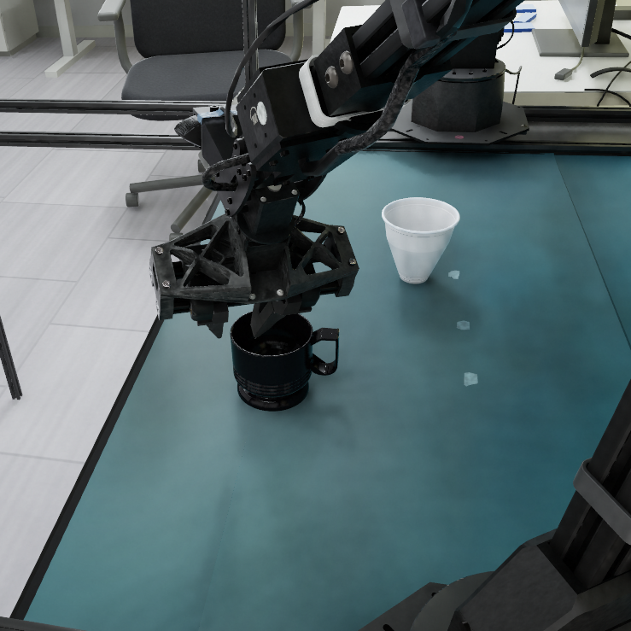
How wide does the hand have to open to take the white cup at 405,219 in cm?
6.6 centimetres.
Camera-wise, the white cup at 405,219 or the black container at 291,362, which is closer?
The black container.
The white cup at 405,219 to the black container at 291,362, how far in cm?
28.7 centimetres.
